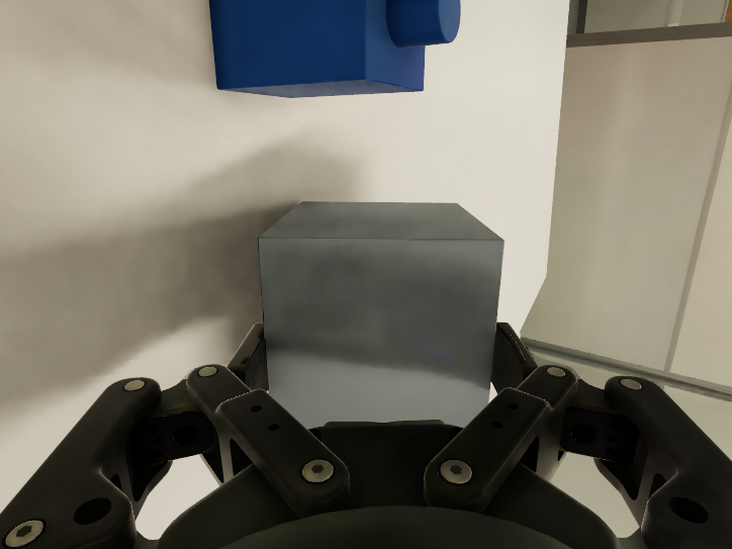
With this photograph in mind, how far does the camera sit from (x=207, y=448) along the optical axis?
12.6 centimetres

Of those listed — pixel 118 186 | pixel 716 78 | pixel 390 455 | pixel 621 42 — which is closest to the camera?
pixel 390 455

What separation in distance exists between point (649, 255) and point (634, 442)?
143.3cm

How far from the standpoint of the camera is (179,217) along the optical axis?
174mm

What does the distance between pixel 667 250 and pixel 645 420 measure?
56.75 inches

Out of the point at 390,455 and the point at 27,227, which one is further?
the point at 27,227

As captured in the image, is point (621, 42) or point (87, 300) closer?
point (87, 300)

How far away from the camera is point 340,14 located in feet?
0.469

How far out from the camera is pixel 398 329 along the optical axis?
0.505 feet

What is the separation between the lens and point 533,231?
759 mm

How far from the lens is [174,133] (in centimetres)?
16.7

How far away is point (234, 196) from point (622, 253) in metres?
1.434

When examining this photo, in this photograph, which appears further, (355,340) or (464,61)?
(464,61)

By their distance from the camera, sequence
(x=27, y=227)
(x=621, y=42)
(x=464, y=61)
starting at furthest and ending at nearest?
(x=621, y=42), (x=464, y=61), (x=27, y=227)

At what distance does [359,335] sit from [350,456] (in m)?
0.061

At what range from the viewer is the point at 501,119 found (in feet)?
1.666

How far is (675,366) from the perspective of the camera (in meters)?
1.356

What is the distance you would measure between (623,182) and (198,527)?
1492 millimetres

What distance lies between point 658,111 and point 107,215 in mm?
1455

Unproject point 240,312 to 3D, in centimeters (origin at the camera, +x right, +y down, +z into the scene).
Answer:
(-5.8, 1.8, 20.9)

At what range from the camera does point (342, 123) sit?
0.253 meters

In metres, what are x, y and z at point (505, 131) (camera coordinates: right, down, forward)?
(0.164, -0.168, 0.525)

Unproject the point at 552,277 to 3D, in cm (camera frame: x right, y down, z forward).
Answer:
(62.5, 1.1, 148.4)
